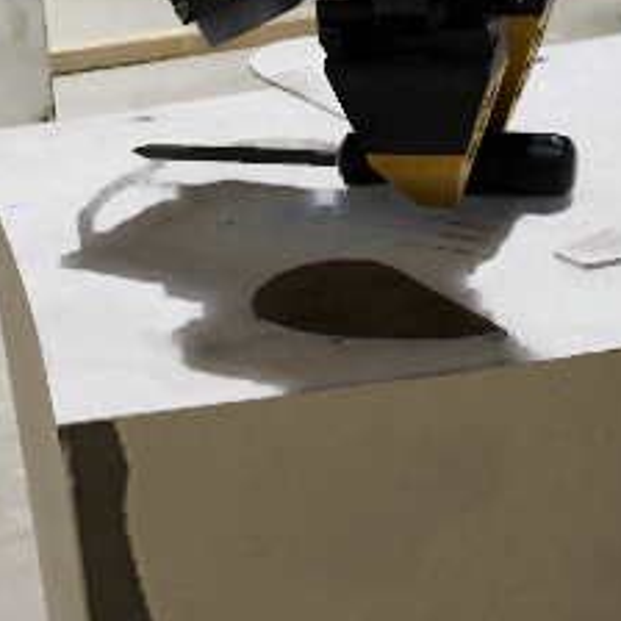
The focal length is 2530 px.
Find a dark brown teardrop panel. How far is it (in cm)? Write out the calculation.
Position in the image: (361, 309)
Endpoints: (249, 302), (457, 302)
Size in pixels = 457 - 249 = 208 px
Physical size ≈ 7.0 cm
Distance from the camera = focal length * physical size / size in pixels = 2530 * 7.0 / 208 = 85.1 cm
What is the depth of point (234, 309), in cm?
86.7
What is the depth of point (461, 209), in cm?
92.6
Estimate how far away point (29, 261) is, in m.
0.93
